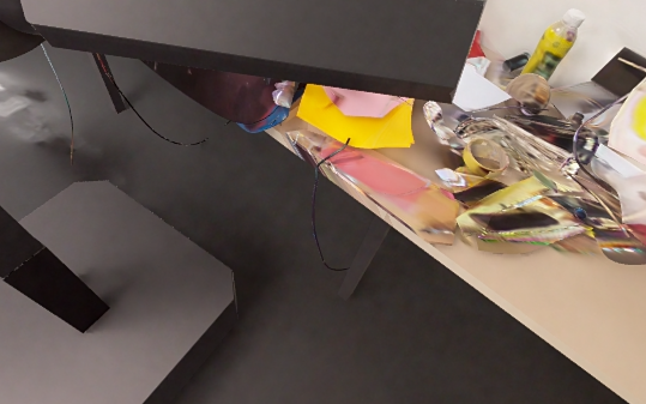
**Question:** Work out how far the orange-pink flat sheet at pixel (438, 211) is from the camera's viewpoint. Reply in plain English.
**Answer:** The image puts the orange-pink flat sheet at pixel (438, 211) at a depth of 67.5 cm.

**Question:** How far is the surface at (344, 83) from where the picture was taken? Reply in plain English.
**Answer:** Relative to the camera, the surface at (344, 83) sits at a depth of 33.1 cm.

**Question:** How far into the scene is the yellow paper sheets at pixel (319, 104), counting from the camera? Reply in plain English.
**Answer:** The image puts the yellow paper sheets at pixel (319, 104) at a depth of 72.4 cm.

